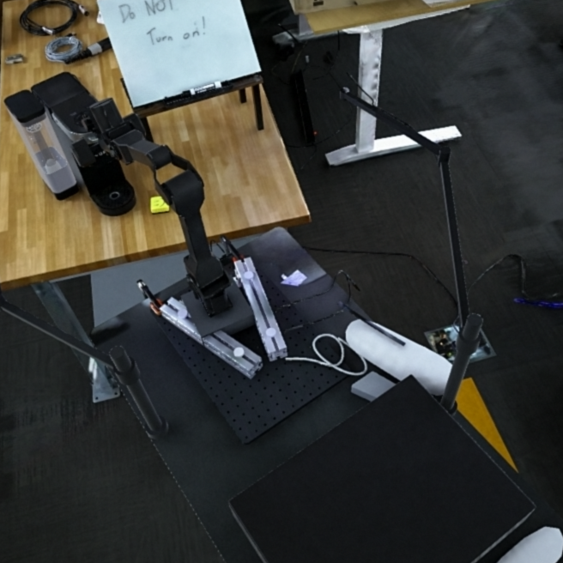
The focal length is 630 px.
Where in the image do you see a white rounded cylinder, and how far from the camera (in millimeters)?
(420, 365), 1414 millimeters

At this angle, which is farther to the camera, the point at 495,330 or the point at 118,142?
the point at 495,330

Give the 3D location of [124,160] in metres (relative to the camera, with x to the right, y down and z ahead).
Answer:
(-0.356, -0.272, 1.430)

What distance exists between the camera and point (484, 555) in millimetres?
1227

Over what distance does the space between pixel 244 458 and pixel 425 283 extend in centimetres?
141.1

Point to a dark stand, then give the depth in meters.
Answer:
(157, 105), 1.855 meters

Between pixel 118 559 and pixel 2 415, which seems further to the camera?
pixel 2 415

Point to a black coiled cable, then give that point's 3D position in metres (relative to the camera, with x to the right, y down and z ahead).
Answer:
[32, 7], at (-1.016, -1.117, 2.593)

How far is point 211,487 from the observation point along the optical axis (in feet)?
4.407

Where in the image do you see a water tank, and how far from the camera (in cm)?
[39, 127], 172.0 cm

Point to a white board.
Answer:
(206,22)

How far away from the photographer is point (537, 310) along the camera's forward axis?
8.031 ft

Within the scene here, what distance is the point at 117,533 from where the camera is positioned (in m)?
2.031

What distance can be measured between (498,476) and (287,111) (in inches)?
96.55

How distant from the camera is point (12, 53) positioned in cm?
242.5

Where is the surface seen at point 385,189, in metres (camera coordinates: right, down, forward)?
(0.482, -0.426, 2.900)

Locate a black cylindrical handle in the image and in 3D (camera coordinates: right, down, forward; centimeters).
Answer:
(97,50), at (-68.6, -86.2, 236.6)

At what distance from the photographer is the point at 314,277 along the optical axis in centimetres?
166.7

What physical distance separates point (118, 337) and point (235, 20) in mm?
998

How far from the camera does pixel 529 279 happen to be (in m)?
2.540

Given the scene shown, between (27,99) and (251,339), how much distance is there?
0.901 meters

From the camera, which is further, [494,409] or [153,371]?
[494,409]

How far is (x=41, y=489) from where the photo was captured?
2.136 metres
